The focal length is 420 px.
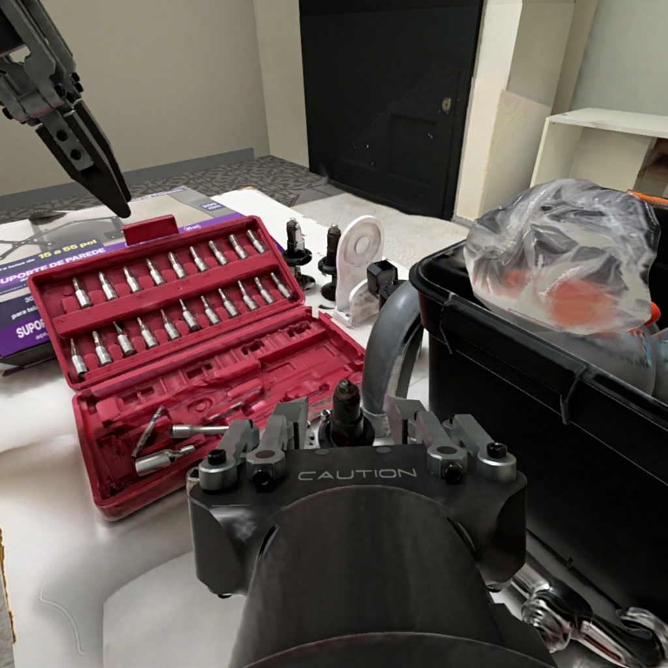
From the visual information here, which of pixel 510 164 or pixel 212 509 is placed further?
pixel 510 164

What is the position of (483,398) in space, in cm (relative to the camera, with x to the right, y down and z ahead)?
(8.6, 3.7, 24.4)

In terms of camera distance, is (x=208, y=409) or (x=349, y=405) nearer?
(x=349, y=405)

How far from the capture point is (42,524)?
28.4 cm

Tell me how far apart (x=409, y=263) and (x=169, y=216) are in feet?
4.265

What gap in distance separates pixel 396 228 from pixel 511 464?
1.899 m

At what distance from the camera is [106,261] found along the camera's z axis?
42.1 centimetres

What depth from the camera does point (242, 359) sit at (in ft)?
1.290

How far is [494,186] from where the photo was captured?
182.6 centimetres

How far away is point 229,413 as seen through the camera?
34.6cm

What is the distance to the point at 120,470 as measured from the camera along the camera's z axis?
30.9cm

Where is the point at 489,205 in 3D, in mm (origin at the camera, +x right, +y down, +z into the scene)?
(689, -567, 1871)

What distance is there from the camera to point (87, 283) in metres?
0.414

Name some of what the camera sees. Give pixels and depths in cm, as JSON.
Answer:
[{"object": "socket extension bar", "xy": [173, 429], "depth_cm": 31.7}, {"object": "silver socket adapter", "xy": [156, 464], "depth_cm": 29.4}]

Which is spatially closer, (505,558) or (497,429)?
(505,558)

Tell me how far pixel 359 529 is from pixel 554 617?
201 millimetres

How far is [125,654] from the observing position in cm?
20.4

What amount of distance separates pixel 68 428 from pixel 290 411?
262 millimetres
